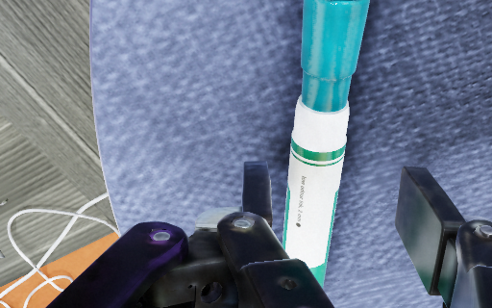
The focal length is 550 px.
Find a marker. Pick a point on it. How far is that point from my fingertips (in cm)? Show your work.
Where the fingertips would meet: pixel (331, 191), depth ≈ 17.5 cm
Marker: pixel (319, 154), depth ≈ 16.9 cm
Ahead = object depth - fingertip depth = 16.9 - 17.5 = -0.6 cm
Right of the fingertips ≈ -0.4 cm
Down from the fingertips ≈ -1.2 cm
Straight-line distance = sqrt(ahead^2 + right^2 + down^2) = sqrt((-0.6)^2 + (-0.4)^2 + (-1.2)^2) = 1.4 cm
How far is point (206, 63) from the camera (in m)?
0.169
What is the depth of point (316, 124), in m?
0.163
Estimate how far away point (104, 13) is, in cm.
15.9
